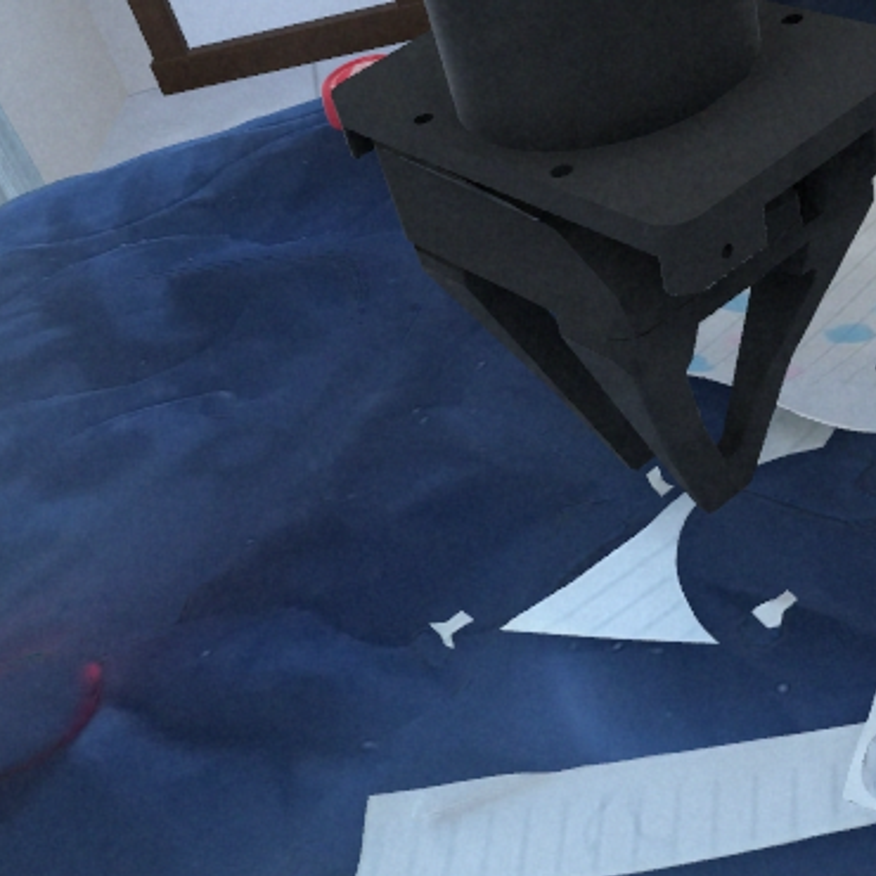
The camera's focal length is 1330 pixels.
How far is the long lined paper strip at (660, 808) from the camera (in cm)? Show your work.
True span ≈ 10.0 cm
Endpoints: (360, 857), (847, 779)
Span in pixels = √((847 − 360)² + (857 − 779)²) = 493 px
Depth = focal length × true span ÷ span in pixels = 1330 × 10.0 ÷ 493 = 27.0 cm
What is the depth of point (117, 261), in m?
0.49
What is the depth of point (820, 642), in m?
0.29
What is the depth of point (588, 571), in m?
0.32
